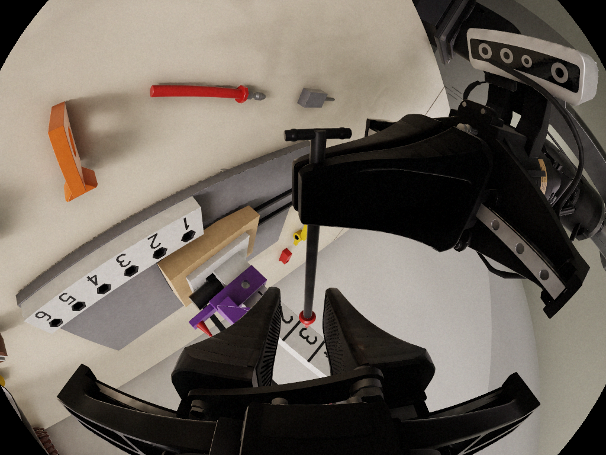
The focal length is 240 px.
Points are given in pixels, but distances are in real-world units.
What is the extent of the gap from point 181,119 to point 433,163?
13.1cm

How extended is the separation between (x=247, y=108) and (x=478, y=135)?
5.65 inches

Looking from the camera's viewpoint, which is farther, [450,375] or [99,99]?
[450,375]

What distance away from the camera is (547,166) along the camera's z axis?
0.311 ft

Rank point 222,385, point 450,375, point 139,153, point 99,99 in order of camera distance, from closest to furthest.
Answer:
point 222,385, point 99,99, point 139,153, point 450,375

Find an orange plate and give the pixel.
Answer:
[73, 169]

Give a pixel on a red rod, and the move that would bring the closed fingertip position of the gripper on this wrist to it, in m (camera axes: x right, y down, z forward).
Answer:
(164, 90), offset (-0.068, -0.107, -0.034)

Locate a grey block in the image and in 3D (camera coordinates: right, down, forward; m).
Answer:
(309, 99), at (0.005, -0.105, 0.174)

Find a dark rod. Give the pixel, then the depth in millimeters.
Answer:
(305, 316), 139 millimeters

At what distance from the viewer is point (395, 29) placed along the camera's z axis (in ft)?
0.587

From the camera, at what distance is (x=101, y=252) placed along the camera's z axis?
11.1cm

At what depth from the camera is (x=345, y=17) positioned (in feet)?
0.428

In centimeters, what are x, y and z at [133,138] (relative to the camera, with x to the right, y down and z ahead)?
(-9.2, -4.8, 9.8)

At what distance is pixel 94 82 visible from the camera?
60 mm

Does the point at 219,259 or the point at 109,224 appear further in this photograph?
the point at 219,259

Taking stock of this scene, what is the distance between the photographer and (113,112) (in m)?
0.078

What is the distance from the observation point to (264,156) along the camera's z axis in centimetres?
20.1

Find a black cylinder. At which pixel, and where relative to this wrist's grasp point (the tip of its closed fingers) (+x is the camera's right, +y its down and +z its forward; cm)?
(212, 282), offset (-7.9, 0.8, 7.2)

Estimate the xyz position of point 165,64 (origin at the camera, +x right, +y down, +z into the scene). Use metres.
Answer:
(-0.067, -0.080, 0.082)

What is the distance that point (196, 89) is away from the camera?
10.1 centimetres

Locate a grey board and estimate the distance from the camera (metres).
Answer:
[152, 276], 0.181 metres

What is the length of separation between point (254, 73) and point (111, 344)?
0.312m

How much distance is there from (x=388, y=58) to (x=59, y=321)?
0.407 m
